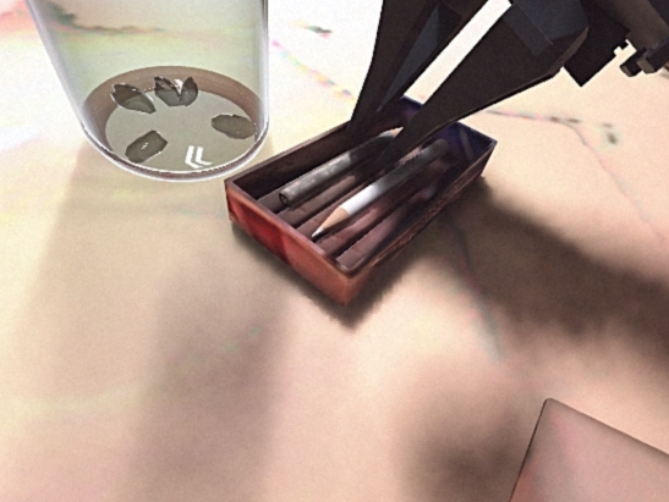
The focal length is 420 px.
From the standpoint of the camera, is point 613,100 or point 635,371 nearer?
point 635,371

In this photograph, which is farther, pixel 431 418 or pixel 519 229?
pixel 519 229

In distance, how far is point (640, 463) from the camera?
0.408ft

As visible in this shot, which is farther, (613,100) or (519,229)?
(613,100)

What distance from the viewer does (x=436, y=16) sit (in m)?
0.17

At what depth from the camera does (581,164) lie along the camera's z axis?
0.754 feet

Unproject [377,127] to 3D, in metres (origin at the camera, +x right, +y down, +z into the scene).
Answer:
(0.025, -0.059, 0.209)

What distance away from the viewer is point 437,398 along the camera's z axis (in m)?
0.14

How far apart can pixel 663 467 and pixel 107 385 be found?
0.18 meters

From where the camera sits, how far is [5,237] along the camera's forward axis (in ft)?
0.53

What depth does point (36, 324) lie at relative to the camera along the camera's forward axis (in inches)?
5.64

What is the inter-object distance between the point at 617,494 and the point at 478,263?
3.83 inches

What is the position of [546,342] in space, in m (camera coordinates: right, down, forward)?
(0.086, 0.037, 0.154)

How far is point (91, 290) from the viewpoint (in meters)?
0.15

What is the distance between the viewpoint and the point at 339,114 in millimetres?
229

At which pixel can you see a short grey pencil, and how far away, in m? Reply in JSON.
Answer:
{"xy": [363, 153], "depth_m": 0.187}

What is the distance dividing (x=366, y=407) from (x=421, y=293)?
0.05 metres

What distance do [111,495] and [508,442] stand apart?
0.12 meters
